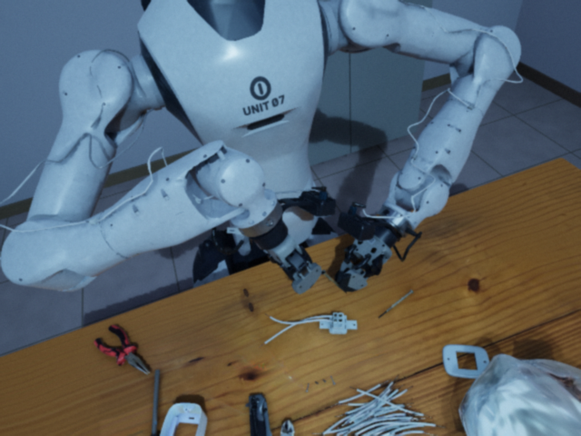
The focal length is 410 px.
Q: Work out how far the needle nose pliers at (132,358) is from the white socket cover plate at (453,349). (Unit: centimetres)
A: around 65.0 cm
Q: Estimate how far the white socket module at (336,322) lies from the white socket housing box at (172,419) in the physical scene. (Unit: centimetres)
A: around 36.0 cm
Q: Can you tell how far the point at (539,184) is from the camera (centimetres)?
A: around 109.5 cm
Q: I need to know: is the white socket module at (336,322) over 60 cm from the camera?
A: yes
